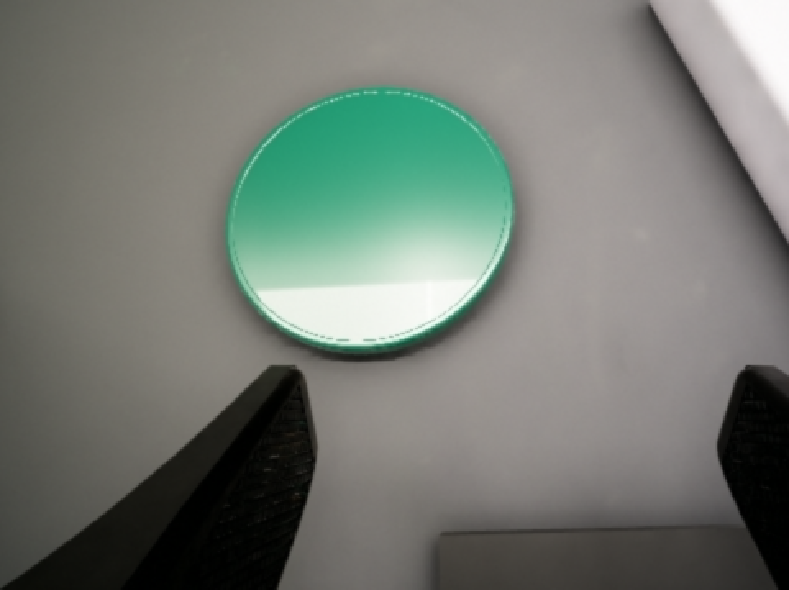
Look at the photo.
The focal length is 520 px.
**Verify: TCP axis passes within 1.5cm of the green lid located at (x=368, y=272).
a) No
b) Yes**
a

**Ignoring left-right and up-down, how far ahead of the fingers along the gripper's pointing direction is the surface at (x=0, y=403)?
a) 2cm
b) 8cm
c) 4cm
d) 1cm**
c

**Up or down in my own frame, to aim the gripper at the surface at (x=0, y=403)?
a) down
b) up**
a

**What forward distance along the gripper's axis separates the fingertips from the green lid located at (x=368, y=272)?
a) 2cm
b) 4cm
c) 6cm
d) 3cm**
c

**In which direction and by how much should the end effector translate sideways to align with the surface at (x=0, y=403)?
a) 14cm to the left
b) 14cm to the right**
a

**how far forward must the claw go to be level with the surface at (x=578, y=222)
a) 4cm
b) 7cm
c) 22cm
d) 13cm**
b

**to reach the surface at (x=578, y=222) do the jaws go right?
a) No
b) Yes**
b

